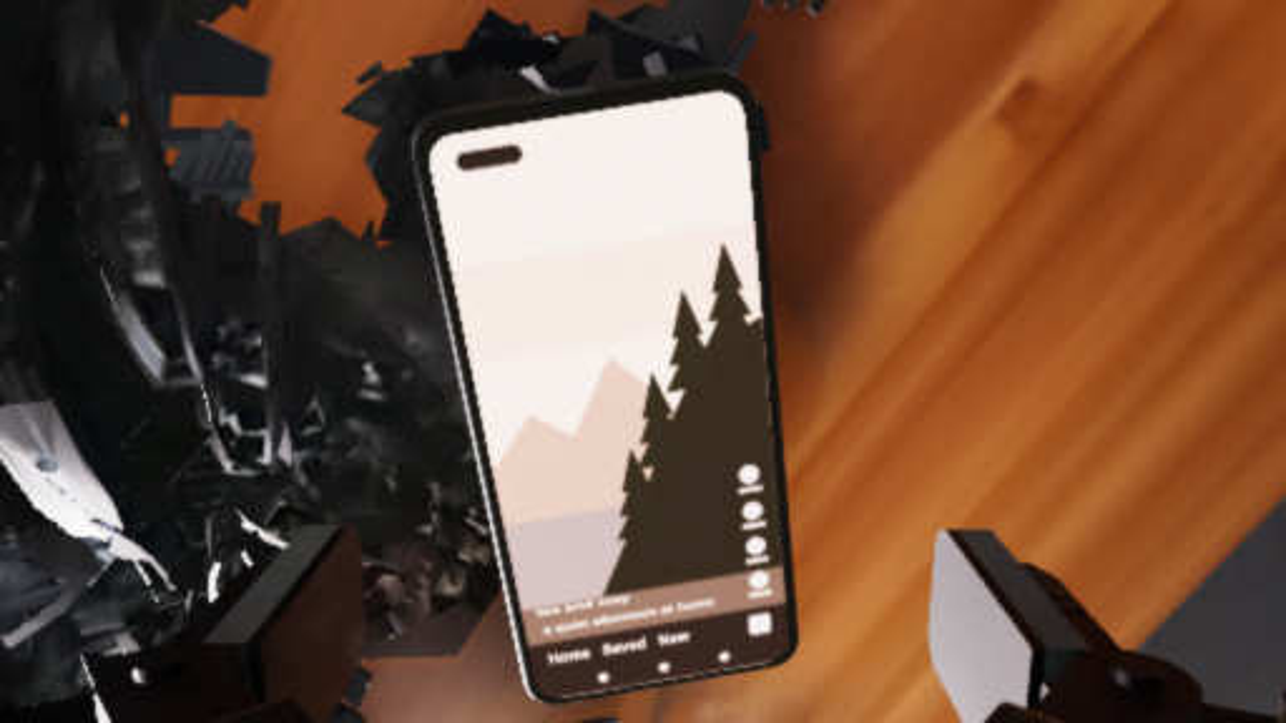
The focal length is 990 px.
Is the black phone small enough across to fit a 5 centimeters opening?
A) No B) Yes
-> A)
